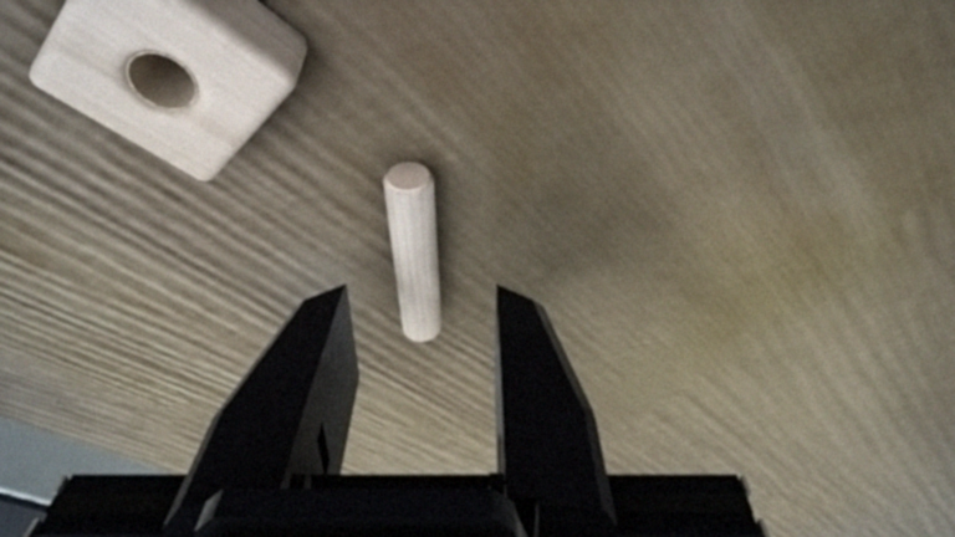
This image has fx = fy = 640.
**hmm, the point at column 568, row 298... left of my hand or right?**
right

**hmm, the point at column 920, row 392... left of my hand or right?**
right

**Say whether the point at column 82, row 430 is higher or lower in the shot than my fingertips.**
lower

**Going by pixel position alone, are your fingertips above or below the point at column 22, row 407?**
above

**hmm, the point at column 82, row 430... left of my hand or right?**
left

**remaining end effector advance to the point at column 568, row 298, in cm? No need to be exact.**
2 cm

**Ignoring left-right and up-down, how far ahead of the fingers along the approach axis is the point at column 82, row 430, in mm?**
36 mm

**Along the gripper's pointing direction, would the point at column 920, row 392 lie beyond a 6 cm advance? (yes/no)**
no

